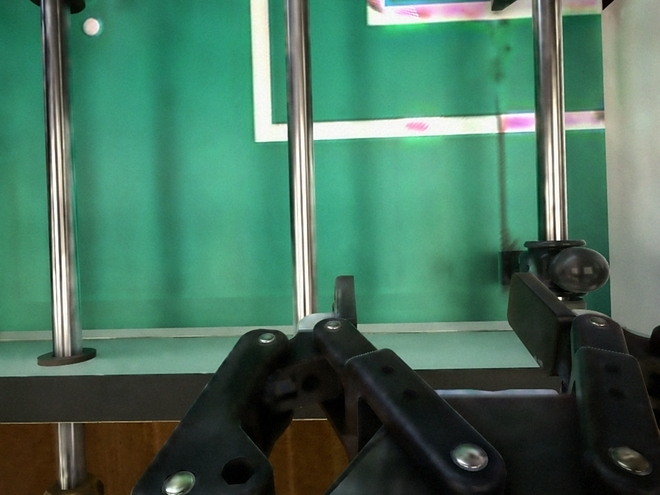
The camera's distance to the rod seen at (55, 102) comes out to 255mm.
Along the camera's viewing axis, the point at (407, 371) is 93mm out.
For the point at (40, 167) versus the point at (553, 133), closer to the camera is the point at (553, 133).
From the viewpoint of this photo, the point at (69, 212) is 258mm away.
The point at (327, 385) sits 120mm from the camera.
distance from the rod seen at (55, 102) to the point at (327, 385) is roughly 248mm
